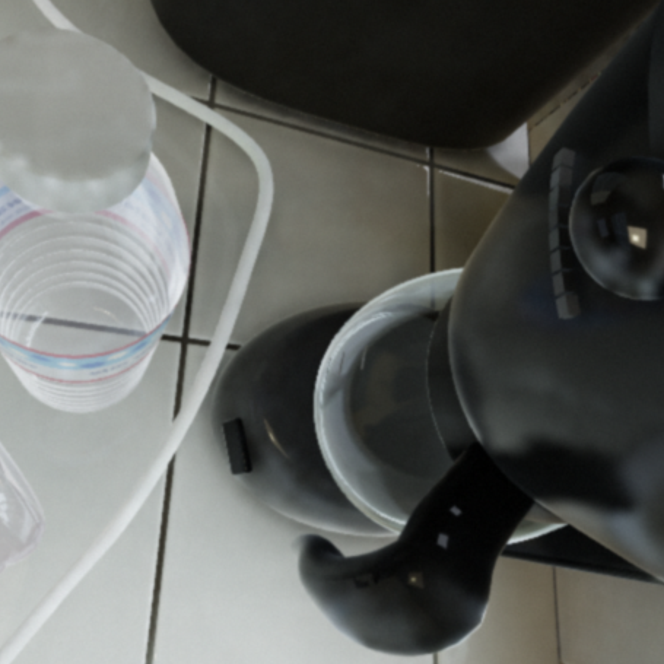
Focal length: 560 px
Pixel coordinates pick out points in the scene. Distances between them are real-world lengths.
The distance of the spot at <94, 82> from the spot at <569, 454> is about 11 cm.
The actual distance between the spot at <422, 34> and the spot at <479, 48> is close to 3 cm.
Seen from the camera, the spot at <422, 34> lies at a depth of 28 cm.
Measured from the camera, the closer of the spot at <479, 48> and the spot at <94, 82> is the spot at <94, 82>.
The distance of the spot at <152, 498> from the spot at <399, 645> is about 16 cm.
